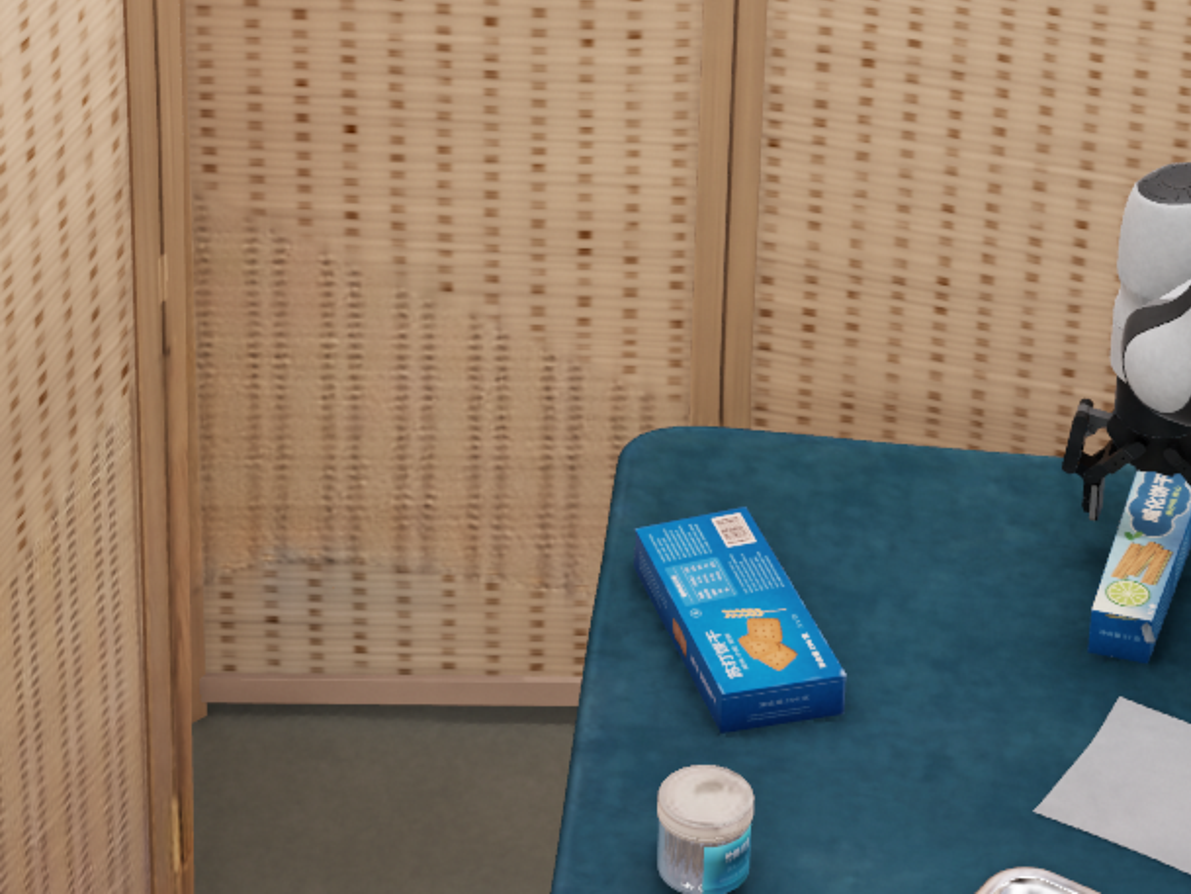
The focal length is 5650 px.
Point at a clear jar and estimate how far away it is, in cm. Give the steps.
Location: (673, 853)
Endpoints: (657, 857), (748, 859)
Size in the image = √((748 − 657)² + (859 − 857)²) = 91 px
Real size ≈ 6.9 cm
Depth = focal length × real size / size in the image = 5650 × 6.9 / 91 = 428.4 cm
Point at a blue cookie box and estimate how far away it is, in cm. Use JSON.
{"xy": [1125, 583], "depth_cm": 447.8}
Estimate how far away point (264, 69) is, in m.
5.03
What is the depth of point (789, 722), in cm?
440.0
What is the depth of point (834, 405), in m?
5.26
